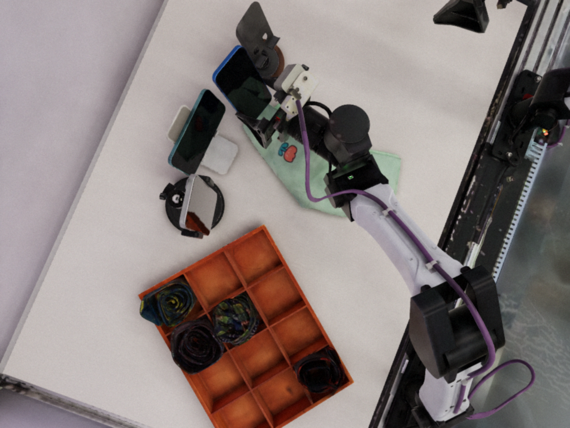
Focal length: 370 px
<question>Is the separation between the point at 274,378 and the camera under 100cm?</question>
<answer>yes</answer>
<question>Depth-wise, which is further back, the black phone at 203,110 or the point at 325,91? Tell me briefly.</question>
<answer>Probably the point at 325,91.</answer>
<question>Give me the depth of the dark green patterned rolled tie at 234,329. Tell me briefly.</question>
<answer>I'd estimate 67.2cm.</answer>
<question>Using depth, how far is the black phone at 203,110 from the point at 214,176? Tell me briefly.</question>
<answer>Roughly 14.1cm in a straight line.</answer>
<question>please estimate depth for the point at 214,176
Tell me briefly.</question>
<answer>I'd say 74.0cm.</answer>
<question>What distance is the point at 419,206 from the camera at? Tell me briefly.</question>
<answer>About 77.7cm.</answer>
